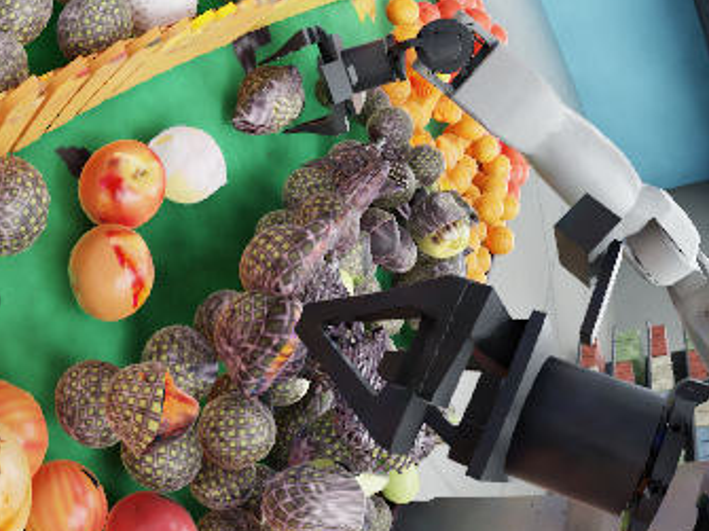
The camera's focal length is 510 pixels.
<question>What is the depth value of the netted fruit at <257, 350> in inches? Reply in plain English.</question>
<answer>From where the picture was taken, the netted fruit at <257, 350> is about 15.6 inches away.</answer>
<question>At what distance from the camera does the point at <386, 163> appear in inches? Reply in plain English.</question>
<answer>The point at <386, 163> sits 21.8 inches from the camera.</answer>
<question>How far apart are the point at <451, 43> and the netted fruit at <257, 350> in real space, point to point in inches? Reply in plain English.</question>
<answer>The netted fruit at <257, 350> lies at a distance from the point at <451, 43> of about 15.2 inches.</answer>
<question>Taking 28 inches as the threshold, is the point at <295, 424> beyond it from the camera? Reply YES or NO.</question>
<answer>NO</answer>
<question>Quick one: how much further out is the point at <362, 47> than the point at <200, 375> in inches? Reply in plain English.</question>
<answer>Relative to the camera, the point at <362, 47> is deeper than the point at <200, 375> by 5.2 inches.</answer>
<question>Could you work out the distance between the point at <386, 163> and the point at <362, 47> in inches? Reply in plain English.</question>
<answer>The segment joining the point at <386, 163> and the point at <362, 47> has a length of 5.7 inches.</answer>
